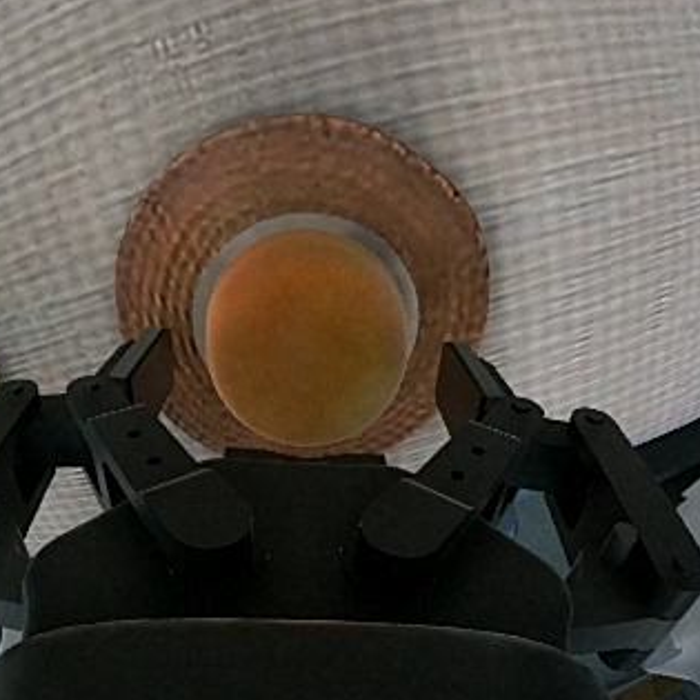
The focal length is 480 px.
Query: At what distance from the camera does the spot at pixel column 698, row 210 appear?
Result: 20 cm
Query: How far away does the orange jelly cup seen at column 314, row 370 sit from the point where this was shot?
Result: 14 cm
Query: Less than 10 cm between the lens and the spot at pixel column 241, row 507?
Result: Yes
